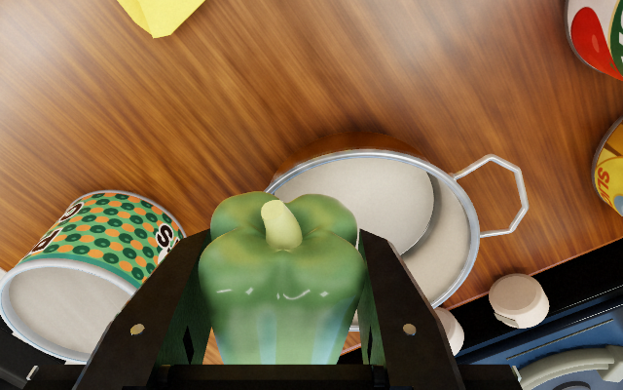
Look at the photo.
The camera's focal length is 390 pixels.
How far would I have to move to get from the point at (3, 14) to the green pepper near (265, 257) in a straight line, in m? Between the point at (3, 14) and the green pepper near (265, 257), the distance is 0.144 m.
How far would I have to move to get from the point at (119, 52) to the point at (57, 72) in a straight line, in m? Between the point at (119, 52) and the point at (57, 72), the distance is 0.029 m.
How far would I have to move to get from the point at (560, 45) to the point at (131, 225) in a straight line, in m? Between the point at (560, 45) and the point at (131, 225), the distance is 0.192 m.
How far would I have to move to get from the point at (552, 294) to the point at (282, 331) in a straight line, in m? Between the point at (552, 294) and the point at (282, 331), the distance is 0.175 m.
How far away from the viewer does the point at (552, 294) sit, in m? Measured from the camera, the point at (552, 294) is 0.210 m away.
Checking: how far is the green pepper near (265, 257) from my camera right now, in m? Seen from the camera, the green pepper near (265, 257) lies at a depth of 0.095 m.
